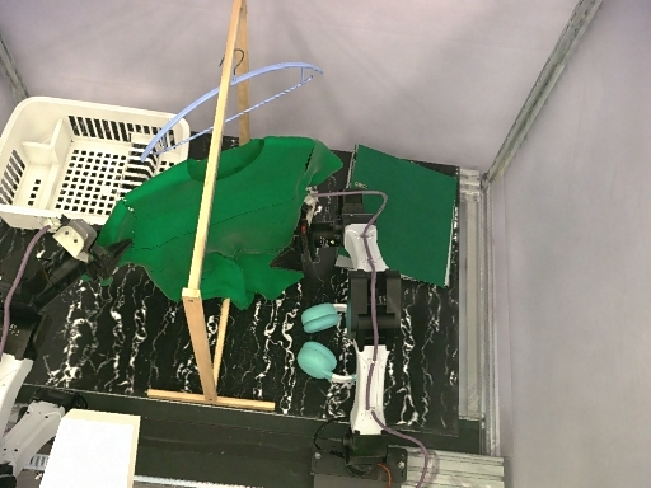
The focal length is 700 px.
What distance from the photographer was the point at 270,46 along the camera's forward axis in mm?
1544

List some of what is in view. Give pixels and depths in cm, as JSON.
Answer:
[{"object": "light blue hanger", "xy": [240, 79], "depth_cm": 130.8}, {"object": "wooden rack", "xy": [240, 33], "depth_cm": 134.4}, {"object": "white plastic basket", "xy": [37, 116], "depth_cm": 168.5}]

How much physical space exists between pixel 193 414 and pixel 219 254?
35.0 centimetres

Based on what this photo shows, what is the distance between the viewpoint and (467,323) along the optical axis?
167.7cm

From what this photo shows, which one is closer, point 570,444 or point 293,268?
point 570,444

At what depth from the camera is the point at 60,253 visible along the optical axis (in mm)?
1149

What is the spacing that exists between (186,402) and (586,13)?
113.4 cm

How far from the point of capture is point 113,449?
1.607 feet

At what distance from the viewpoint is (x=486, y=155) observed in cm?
185.1

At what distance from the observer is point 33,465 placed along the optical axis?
1.419 m

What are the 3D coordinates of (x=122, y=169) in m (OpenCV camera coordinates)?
(-0.505, -0.185, 1.740)

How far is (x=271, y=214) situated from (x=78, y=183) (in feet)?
1.928

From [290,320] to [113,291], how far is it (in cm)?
41.2

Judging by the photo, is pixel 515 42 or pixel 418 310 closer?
pixel 515 42

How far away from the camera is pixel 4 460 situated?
1132 millimetres

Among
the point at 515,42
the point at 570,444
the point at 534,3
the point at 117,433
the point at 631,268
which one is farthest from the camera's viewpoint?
the point at 515,42

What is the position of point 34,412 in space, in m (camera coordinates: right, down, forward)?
(-0.529, 0.307, 1.271)

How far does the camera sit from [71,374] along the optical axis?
1.512m
